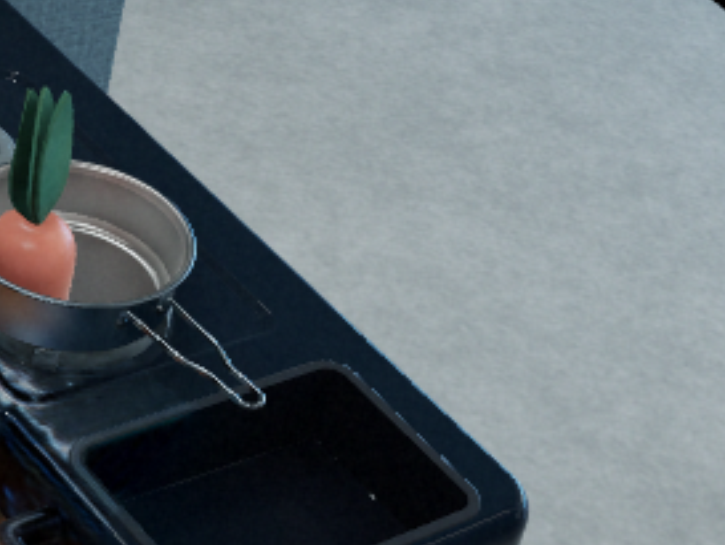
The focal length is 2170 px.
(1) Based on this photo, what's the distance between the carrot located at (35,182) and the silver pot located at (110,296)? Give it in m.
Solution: distance from the carrot located at (35,182) to the silver pot located at (110,296) is roughly 0.07m
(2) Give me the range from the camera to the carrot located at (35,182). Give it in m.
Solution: From where the picture was taken, the carrot located at (35,182) is about 0.84m away.
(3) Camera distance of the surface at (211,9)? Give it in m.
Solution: The surface at (211,9) appears at a camera distance of 2.61m.
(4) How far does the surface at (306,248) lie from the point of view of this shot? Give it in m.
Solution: In camera coordinates, the surface at (306,248) has a depth of 2.25m.
